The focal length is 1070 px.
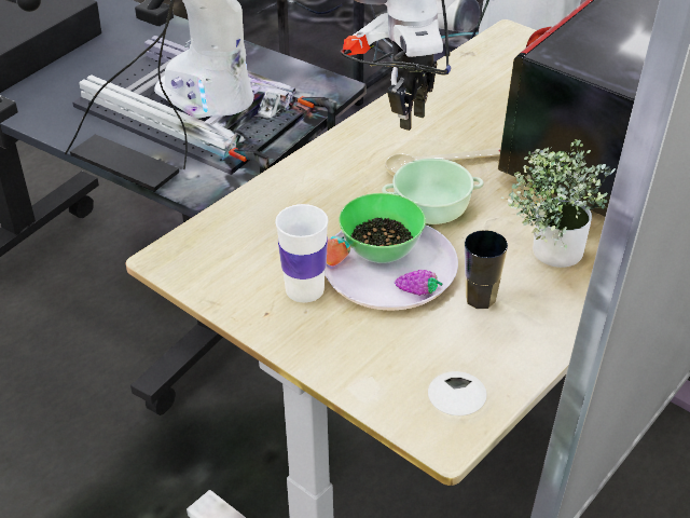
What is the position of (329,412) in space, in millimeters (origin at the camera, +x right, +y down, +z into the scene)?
(-40, 398, 2778)

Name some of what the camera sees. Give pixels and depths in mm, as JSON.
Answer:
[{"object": "purple toy", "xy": [424, 283], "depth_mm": 1870}, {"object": "white cup", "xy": [293, 249], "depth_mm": 1802}, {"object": "green plant", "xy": [554, 241], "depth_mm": 1914}, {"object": "bright green bowl", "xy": [357, 212], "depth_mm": 2010}, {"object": "black cup", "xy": [479, 266], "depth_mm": 1796}]

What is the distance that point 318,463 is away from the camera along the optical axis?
2.009 metres

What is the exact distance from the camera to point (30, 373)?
2.886 metres

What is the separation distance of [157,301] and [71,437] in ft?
1.727

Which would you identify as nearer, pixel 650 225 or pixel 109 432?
pixel 650 225

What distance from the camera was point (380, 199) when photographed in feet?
6.616

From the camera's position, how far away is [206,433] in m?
2.728

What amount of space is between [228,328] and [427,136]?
687 mm

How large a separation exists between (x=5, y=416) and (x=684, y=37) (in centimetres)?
212.9

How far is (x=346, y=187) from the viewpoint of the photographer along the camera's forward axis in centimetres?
214.5

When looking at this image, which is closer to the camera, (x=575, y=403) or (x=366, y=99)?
(x=575, y=403)

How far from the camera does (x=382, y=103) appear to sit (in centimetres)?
237.8

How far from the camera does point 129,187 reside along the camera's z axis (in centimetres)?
222.1

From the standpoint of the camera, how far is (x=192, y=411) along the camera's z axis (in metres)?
2.783

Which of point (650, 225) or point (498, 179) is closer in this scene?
point (650, 225)

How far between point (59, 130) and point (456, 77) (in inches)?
35.27

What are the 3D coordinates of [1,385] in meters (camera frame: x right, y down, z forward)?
(-0.913, 0.337, 2.854)
